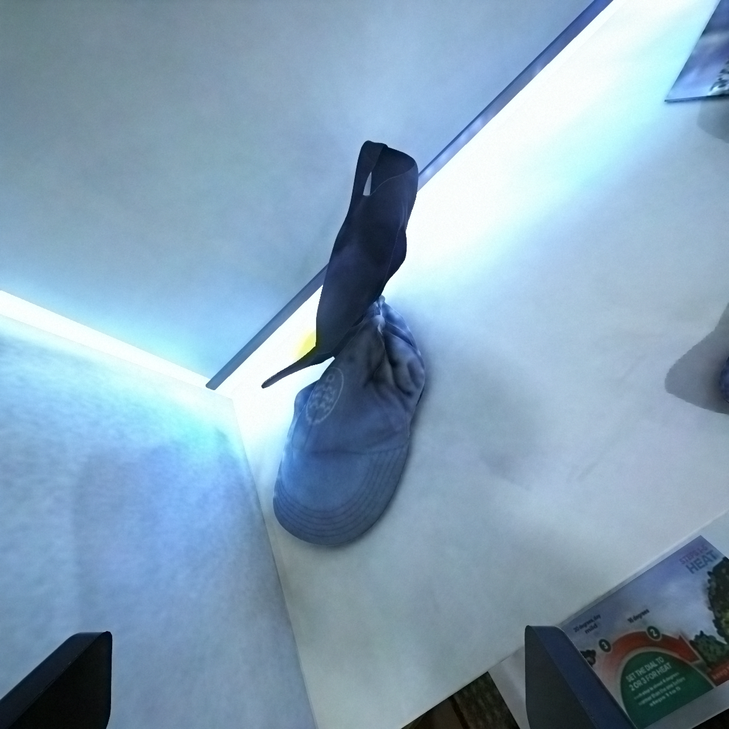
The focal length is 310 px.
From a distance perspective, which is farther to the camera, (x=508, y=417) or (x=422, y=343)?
(x=422, y=343)

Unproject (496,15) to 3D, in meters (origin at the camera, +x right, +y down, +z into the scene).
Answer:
(0.135, -0.356, 0.315)

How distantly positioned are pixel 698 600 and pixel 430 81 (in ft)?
1.848

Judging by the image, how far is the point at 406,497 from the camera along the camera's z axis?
0.282 meters

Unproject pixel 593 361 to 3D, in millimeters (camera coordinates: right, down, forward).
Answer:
(184, -2, 247)

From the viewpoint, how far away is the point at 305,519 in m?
0.293

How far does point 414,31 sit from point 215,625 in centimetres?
55.1

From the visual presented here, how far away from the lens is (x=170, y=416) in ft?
1.185

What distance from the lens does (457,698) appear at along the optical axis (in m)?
0.791

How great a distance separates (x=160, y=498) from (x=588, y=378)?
0.383 metres

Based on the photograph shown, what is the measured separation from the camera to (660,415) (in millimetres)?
213

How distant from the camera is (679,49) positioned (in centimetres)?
31.8

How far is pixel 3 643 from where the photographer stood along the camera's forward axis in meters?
0.161

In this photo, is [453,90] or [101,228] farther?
[453,90]

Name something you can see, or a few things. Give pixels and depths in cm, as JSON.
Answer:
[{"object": "blue-grey cap", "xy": [384, 383], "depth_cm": 28.4}, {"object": "dark blue cap", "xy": [385, 218], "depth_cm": 24.0}]

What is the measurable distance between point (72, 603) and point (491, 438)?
0.311 m

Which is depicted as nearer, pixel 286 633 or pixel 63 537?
pixel 63 537

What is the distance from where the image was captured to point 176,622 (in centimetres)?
22.5
